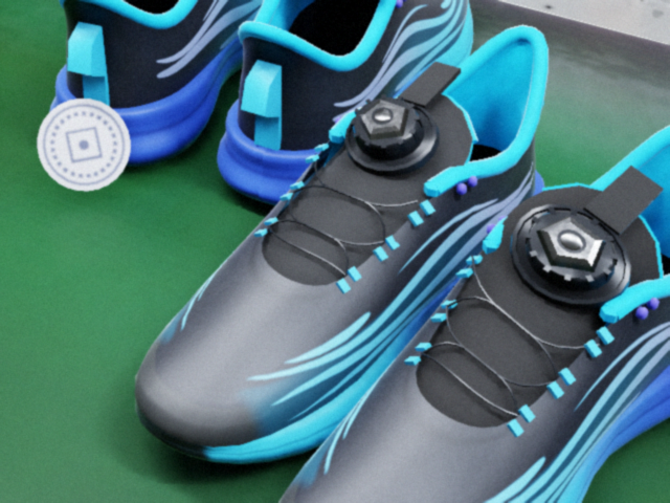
Range to the spot at (x=358, y=117)? Answer: Approx. 53.9 cm.
Depth to the spot at (x=293, y=361), please. Answer: Approx. 50.4 cm.
the depth at the spot at (x=87, y=301)? Answer: Approx. 60.2 cm.
What depth would a depth sensor at the camera report for the spot at (x=571, y=85)? Answer: Approx. 76.6 cm.
